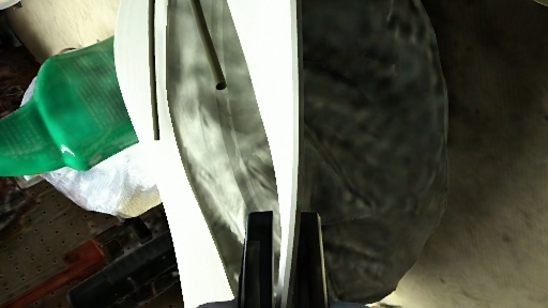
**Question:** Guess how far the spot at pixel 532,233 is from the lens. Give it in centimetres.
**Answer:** Maybe 27.5 centimetres.

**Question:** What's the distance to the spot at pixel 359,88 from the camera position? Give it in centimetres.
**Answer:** Around 23.0 centimetres.

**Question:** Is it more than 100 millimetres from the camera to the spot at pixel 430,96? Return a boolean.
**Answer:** true

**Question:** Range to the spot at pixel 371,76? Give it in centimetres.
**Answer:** The depth is 22.9 centimetres.

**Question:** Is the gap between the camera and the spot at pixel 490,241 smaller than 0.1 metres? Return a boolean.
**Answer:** false

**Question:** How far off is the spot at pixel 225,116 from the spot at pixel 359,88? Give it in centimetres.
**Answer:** Straight line: 13.6 centimetres.

